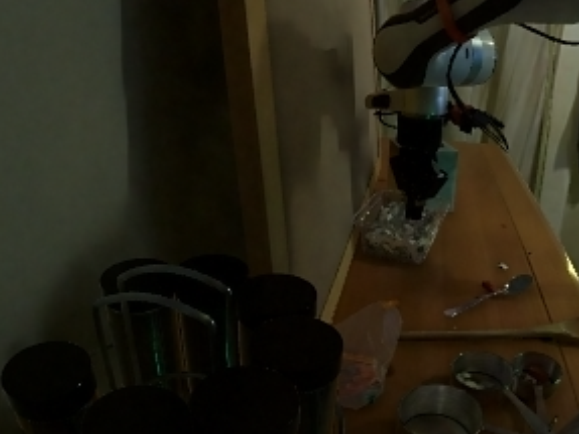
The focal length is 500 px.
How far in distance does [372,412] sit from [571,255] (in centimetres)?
226.1

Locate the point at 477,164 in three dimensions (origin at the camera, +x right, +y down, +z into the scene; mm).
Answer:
(526, -147, 1337)

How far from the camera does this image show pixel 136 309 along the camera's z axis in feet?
0.88

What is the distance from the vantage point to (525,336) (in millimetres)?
589

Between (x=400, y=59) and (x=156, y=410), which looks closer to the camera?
(x=156, y=410)

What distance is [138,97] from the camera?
357 millimetres

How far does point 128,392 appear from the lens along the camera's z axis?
191mm

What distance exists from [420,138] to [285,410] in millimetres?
632

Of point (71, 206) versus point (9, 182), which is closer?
point (9, 182)

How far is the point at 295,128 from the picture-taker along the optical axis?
0.46m

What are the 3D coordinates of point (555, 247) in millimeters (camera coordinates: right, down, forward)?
(492, 55, 838)

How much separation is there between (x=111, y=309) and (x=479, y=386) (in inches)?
16.29

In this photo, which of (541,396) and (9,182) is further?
(541,396)

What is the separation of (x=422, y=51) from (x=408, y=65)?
0.03 m

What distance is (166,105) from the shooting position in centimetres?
40.2

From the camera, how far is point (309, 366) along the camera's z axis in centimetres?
21.1

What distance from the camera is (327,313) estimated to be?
0.63 m

